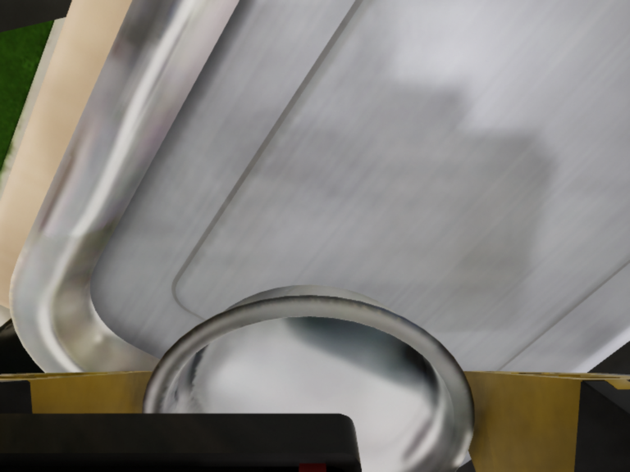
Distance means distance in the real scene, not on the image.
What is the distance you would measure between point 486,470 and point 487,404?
0.052ft

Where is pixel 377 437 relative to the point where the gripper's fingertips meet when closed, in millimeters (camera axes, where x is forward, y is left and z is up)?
(10, -20, -16)

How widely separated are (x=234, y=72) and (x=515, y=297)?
0.108 meters

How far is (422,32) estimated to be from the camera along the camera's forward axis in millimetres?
121

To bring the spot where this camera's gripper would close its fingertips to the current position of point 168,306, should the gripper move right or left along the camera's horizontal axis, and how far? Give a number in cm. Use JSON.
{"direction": "left", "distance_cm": 4.7}

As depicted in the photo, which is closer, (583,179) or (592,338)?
(583,179)

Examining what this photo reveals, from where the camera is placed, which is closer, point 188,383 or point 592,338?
point 188,383

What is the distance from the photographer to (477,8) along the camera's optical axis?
0.118 m

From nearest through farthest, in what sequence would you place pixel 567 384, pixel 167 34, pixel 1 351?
pixel 567 384 → pixel 167 34 → pixel 1 351

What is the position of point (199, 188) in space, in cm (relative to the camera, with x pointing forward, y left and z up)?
(14.6, 3.3, 1.4)

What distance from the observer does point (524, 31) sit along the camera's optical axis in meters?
0.120

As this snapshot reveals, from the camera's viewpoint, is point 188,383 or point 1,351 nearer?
point 188,383

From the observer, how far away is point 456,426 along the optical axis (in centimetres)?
12.5

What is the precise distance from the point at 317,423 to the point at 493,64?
10.3 cm

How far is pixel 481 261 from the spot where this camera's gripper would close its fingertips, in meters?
0.065

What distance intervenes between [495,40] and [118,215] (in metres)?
0.113

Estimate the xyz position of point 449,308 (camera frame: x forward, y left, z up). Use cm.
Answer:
(16.1, -4.3, -2.3)

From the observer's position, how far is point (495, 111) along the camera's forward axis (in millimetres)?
130

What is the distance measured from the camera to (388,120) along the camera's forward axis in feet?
0.434

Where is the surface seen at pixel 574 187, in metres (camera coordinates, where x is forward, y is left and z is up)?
(0.139, -0.072, 0.014)

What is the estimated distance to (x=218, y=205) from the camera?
148 mm

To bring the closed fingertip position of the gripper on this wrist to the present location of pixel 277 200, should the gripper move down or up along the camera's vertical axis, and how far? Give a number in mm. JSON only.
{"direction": "up", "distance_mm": 55}

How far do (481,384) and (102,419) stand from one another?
0.093 meters

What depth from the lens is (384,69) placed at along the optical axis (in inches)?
4.96

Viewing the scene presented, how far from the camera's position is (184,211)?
15.0 centimetres

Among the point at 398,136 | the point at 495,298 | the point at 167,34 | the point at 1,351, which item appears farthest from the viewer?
the point at 1,351

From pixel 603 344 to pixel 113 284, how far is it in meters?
0.163
